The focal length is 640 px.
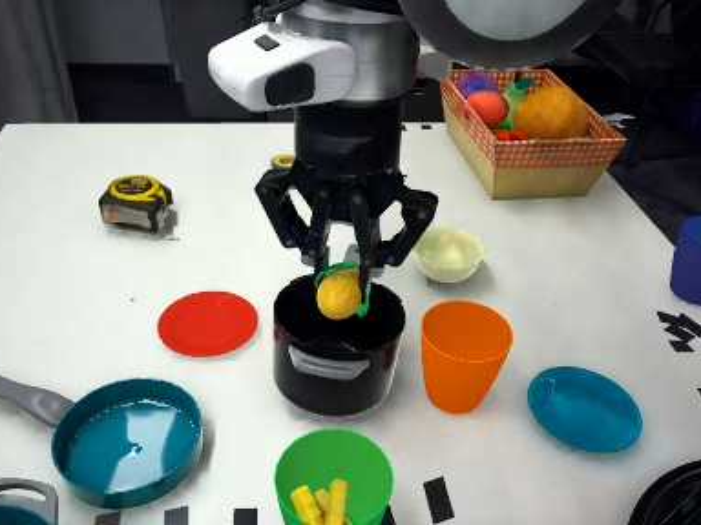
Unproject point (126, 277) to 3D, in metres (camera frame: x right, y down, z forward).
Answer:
(-0.245, 0.017, 0.708)

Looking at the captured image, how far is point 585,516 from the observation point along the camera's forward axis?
19.58 inches

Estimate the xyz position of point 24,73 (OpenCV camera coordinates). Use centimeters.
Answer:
(-100.3, -58.2, 198.8)

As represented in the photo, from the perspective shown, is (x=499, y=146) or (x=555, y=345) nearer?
(x=555, y=345)

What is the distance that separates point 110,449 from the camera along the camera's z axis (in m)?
0.523

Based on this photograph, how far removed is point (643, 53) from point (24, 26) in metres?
1.994

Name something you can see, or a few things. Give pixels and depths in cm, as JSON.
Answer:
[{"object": "orange cup", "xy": [455, 380], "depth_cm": 53.3}, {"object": "toy corn", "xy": [342, 294], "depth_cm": 49.1}, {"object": "small teal dish", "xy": [608, 418], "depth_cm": 57.3}, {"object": "small teal frying pan", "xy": [130, 447], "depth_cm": 52.5}]

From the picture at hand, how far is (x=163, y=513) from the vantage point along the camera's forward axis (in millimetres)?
482

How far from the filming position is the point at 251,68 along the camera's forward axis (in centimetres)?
36.7

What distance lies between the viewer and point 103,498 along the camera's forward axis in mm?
468

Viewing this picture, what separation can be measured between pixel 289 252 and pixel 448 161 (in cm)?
33.7

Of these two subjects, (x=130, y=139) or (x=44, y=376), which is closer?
(x=44, y=376)

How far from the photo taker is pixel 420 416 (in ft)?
1.870

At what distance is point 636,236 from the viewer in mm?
830

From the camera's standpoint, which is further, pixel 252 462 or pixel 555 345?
pixel 555 345

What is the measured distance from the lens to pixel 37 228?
776mm

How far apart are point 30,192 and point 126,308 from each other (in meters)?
0.292

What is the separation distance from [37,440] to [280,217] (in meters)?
0.274
